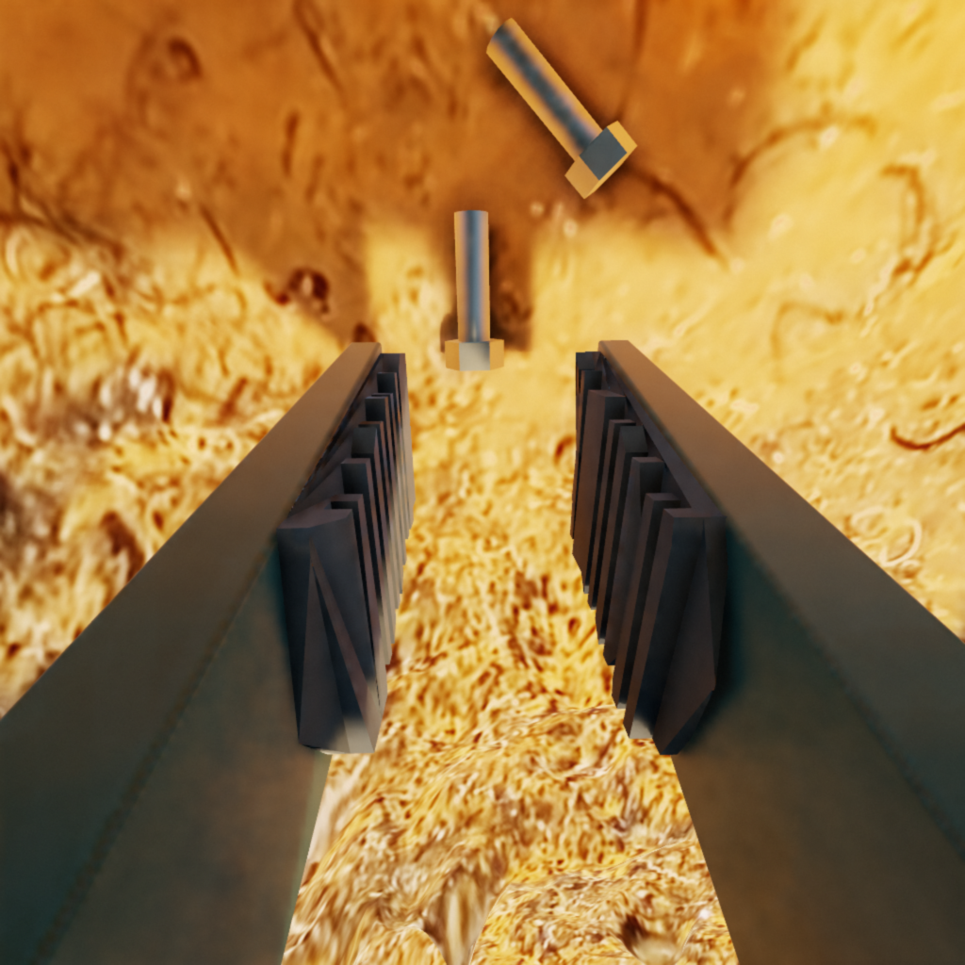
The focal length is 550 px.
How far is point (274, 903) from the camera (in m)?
0.034
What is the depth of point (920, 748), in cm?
2.2
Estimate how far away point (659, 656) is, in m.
0.043
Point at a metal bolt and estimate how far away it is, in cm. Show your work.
Location: (469, 291)
Edge pixels: (474, 210), (474, 370)
Size in pixels = 370 - 210 = 160 px
Actual size ≈ 2.7 cm
Depth = focal length · actual size / size in pixels = 550 · 2.7 / 160 = 9.3 cm
